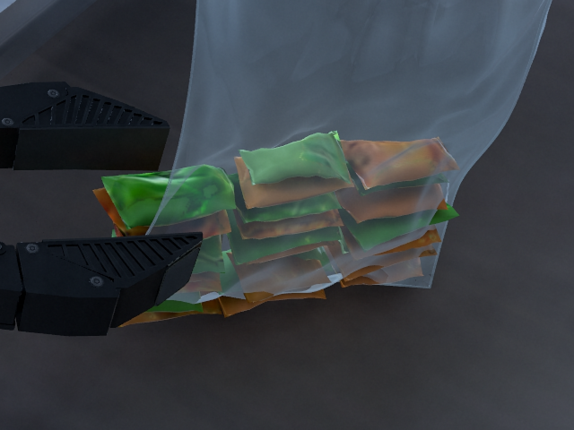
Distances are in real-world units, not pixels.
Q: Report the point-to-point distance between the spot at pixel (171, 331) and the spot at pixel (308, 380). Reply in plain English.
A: Somewhere around 2.7 inches.
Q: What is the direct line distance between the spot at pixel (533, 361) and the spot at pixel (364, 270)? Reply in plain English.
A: 3.8 inches or so.
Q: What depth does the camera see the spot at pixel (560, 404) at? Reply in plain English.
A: Somewhere near 22.9 inches.
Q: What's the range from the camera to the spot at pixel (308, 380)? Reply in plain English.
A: I'd say 22.6 inches.
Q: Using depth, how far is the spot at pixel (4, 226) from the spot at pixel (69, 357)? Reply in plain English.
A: About 3.4 inches, straight-line.
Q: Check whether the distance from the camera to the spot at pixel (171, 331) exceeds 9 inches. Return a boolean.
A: true
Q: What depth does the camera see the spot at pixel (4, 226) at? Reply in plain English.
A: It's about 24.2 inches away.
